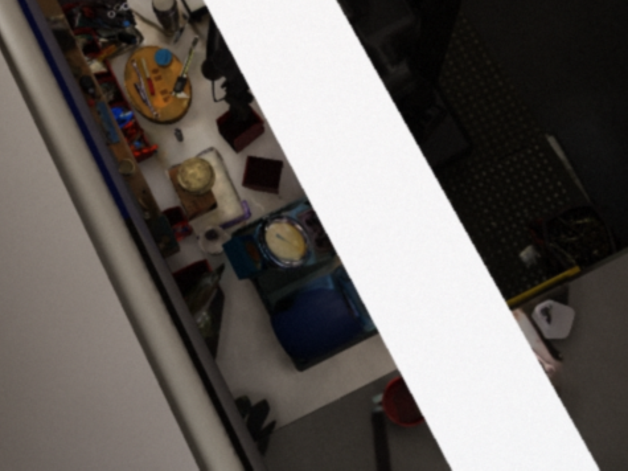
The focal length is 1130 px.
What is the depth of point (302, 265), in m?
3.63
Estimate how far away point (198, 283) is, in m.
3.76
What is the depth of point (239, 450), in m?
2.84
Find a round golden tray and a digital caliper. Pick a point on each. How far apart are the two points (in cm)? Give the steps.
Round golden tray: pixel (163, 87), depth ~ 397.5 cm
Digital caliper: pixel (180, 86), depth ~ 395.3 cm
Difference across the image ~ 6.2 cm
Depth difference = 397.5 - 395.3 = 2.2 cm
Total distance = sqrt(difference across the image**2 + depth difference**2) = sqrt(6.2**2 + 2.2**2) = 6.6 cm
